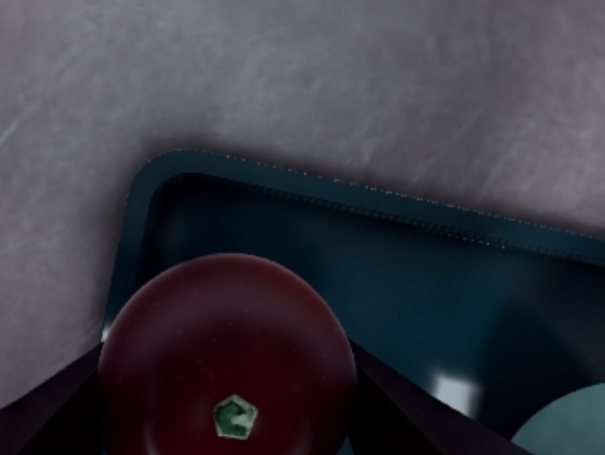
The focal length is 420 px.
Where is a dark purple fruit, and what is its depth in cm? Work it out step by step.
Pixel: (252, 430)
Endpoints: (95, 390), (357, 390)
Span in the image = 357 − 95 = 262 px
Real span ≈ 5.8 cm
Depth = focal length × real span / span in the image = 420 × 5.8 / 262 = 9.3 cm
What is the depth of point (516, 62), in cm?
16.7
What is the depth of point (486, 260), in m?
0.17
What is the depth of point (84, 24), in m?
0.15
